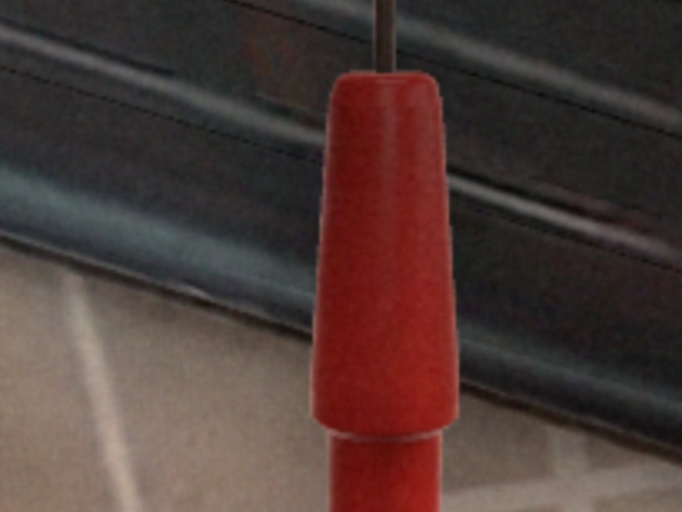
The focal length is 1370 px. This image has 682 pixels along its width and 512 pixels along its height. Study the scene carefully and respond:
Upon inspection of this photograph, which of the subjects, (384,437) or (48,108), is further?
(48,108)

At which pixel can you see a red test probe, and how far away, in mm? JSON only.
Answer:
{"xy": [394, 374], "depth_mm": 88}

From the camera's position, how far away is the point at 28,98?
129 millimetres

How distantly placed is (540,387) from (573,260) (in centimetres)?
1.3

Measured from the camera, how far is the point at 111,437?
138 millimetres

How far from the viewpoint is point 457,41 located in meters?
0.128

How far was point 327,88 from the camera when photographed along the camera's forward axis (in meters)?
0.130

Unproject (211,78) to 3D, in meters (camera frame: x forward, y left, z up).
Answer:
(0.129, 0.012, 0.017)

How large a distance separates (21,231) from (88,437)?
0.025m

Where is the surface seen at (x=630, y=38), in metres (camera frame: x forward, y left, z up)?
(0.129, -0.027, 0.021)

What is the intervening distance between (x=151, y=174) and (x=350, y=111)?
4.7 centimetres

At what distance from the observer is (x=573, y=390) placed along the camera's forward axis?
0.131 m

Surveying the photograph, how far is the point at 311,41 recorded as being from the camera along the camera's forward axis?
0.129 meters

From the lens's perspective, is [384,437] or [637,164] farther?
[637,164]

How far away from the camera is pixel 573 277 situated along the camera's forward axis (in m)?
0.133

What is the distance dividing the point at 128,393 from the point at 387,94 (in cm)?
6.1

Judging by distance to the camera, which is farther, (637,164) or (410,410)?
(637,164)

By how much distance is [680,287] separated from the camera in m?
0.134
